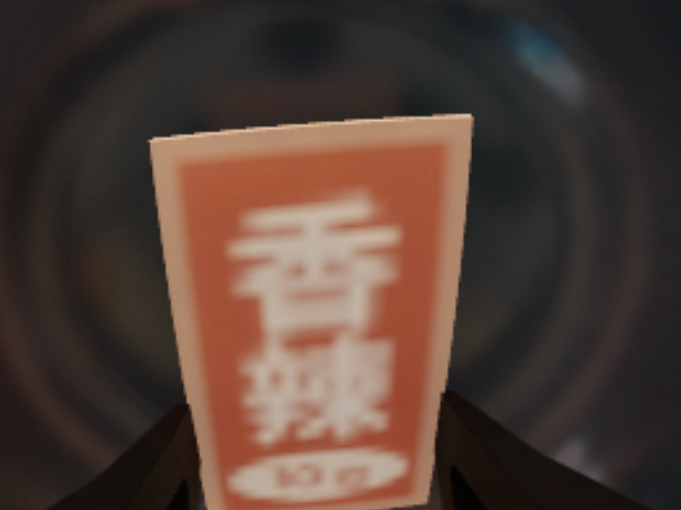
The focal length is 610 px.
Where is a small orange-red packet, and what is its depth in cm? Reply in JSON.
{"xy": [275, 319], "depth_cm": 10.2}
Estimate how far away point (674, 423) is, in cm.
11.7
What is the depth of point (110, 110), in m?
0.12
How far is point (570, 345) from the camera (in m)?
0.14
